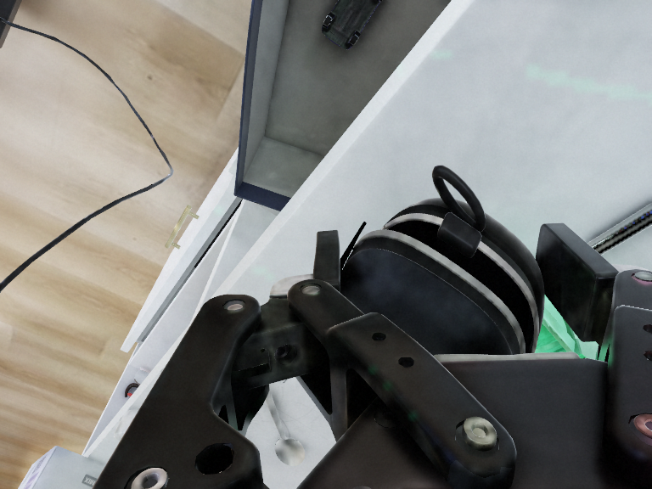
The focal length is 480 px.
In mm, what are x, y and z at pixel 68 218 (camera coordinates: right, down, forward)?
(-684, -69, 1264)

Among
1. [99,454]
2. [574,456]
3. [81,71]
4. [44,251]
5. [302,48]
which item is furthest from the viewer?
[81,71]

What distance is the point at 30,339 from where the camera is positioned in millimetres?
1750

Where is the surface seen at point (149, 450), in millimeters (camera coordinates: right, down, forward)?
(-28, 32, 75)

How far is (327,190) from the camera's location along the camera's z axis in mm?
299

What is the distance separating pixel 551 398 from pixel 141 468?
69 millimetres

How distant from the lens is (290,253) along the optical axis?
13.53 inches

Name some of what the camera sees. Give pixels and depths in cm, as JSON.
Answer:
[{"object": "small dark toy car", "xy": [334, 26], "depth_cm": 41.0}, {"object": "silver spoon", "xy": [286, 446], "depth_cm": 57.2}]

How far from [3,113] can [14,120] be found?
25 millimetres

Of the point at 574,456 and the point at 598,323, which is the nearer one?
the point at 574,456

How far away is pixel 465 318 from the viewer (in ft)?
0.434

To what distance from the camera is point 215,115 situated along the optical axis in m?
0.982

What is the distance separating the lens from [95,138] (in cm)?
106.7

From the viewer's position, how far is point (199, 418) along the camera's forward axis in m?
0.080

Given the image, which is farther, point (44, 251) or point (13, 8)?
point (13, 8)

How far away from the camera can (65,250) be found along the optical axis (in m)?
1.358

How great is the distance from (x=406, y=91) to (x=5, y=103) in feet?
3.623

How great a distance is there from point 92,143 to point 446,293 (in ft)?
3.696
